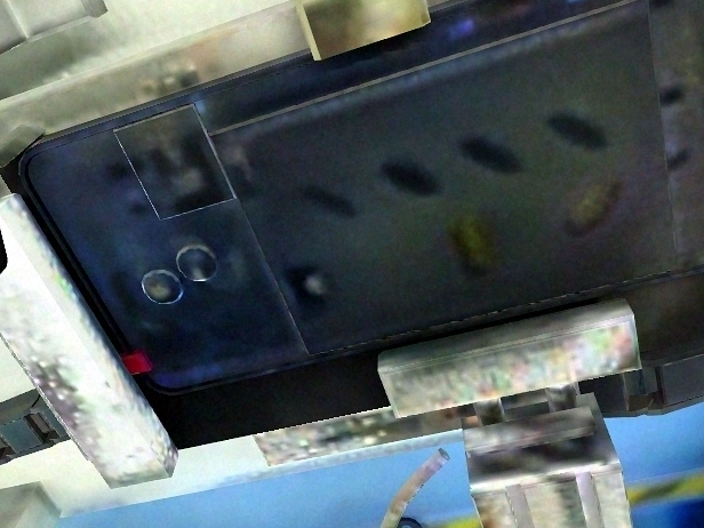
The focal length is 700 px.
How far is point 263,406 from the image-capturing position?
0.647ft

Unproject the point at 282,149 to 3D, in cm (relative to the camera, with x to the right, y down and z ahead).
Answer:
(-1.5, -2.5, 14.9)

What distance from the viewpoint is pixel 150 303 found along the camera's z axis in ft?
0.565

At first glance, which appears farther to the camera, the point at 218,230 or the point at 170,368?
the point at 170,368

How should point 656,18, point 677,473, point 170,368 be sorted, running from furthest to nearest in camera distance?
point 677,473 → point 170,368 → point 656,18

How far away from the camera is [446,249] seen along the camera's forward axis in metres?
0.160

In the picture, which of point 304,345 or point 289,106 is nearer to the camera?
point 289,106

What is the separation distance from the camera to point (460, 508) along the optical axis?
1.452 m

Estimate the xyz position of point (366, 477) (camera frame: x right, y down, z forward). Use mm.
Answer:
(29, 431, 1412)

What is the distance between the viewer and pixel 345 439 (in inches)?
8.13

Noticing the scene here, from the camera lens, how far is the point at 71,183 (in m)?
0.155

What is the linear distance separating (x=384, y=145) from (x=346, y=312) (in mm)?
44

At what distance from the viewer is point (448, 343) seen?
171 mm

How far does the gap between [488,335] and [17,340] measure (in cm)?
11.3

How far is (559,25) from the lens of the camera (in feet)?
0.438

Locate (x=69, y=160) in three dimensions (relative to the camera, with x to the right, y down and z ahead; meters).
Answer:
(-0.063, -0.023, 0.152)

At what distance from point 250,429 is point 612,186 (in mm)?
119

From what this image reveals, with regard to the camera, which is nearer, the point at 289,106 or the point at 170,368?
the point at 289,106

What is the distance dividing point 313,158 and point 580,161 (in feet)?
0.185

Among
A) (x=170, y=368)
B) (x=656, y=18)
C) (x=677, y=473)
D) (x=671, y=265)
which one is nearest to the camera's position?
(x=656, y=18)

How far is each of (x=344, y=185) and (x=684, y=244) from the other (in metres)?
0.078

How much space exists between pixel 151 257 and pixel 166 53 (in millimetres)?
48

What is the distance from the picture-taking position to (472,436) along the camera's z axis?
6.76 inches
